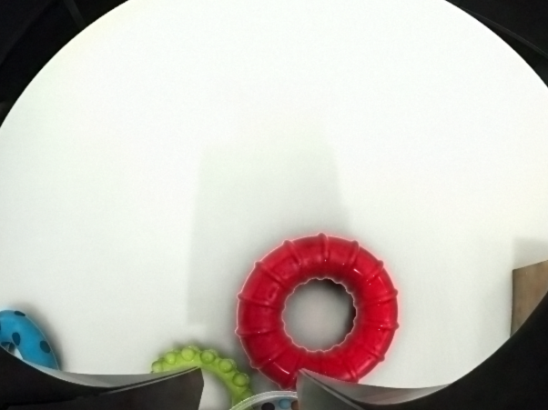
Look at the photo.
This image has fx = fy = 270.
1. In the wrist cam, what up/down offset separates the end effector's pointing axis from the surface at 338,160?
7.7 centimetres up
2. how far till the fingertips are even with the surface at 345,79
16.4 centimetres
3. Is it a move to the right to line the TCP up with the surface at 80,274? Write 1 for yes and 0 for no.
0
4. The red ring at pixel 309,256: nearer than 15 centimetres to the end effector's fingertips? Write 1 for yes and 0 for no.
1
